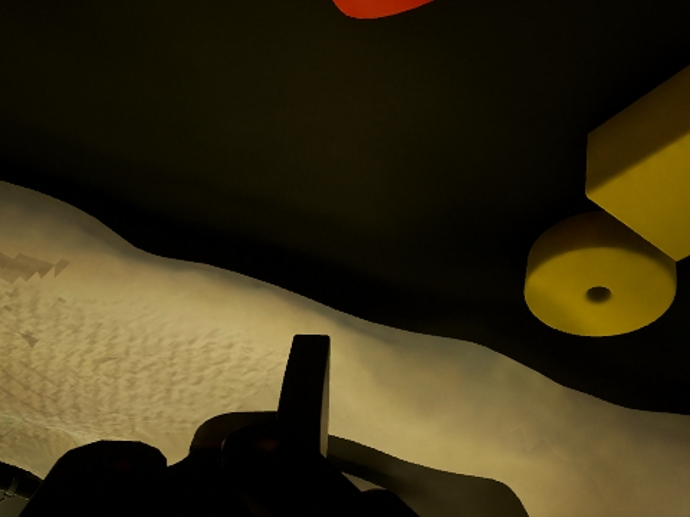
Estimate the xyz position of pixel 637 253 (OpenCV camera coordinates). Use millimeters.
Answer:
(67, -1, 196)

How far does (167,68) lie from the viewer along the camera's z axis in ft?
0.602

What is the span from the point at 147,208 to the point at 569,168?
103mm

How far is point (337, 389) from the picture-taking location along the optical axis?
215mm

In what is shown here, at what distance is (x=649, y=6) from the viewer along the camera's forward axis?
0.162 meters

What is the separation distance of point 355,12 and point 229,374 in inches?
5.03

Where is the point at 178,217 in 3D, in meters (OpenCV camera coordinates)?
(-0.041, -0.010, 0.219)

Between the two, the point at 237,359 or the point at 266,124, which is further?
the point at 237,359

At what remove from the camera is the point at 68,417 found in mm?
241

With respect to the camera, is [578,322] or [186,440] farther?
[186,440]

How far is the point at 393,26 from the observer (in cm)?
17.1

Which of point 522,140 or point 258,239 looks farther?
point 258,239

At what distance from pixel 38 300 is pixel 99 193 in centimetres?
3.0

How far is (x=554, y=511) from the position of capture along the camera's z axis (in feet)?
0.744

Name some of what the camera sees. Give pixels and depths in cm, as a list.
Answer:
- yellow block (653, 175): 17.0 cm

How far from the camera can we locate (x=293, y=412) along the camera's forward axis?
0.130 meters

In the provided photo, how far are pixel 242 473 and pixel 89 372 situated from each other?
12.6 cm

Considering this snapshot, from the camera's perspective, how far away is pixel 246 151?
200 millimetres
